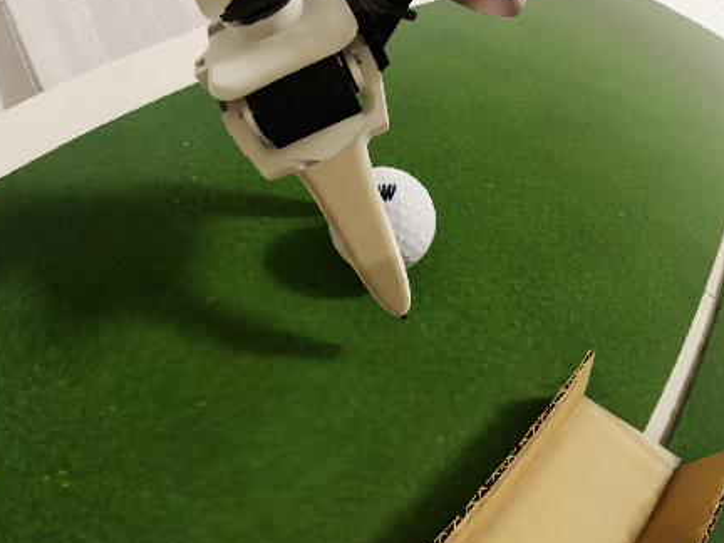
Query: how far apart pixel (91, 128) and pixel (188, 371)
(in cm) Answer in JSON.
Result: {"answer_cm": 18.3}
Query: Camera-to-pixel (91, 128) range in cm? Answer in JSON.
Result: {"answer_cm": 28.2}
Query: Depth reading at pixel (314, 41) in cm? Answer in JSON.
Result: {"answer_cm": 14.0}
